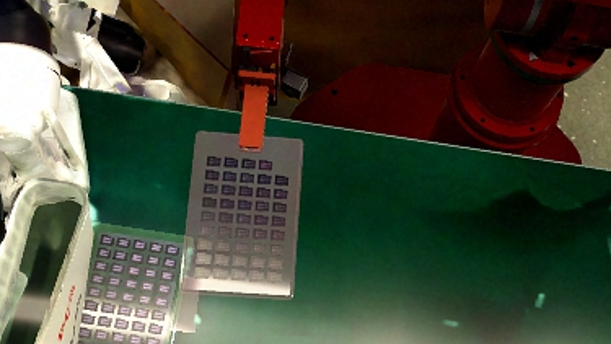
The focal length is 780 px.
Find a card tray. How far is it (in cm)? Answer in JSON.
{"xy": [147, 307], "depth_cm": 81.5}
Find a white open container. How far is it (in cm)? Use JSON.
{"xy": [52, 230], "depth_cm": 83.8}
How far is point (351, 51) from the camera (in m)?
1.505
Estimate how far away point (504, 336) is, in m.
0.853
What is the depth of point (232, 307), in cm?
83.3
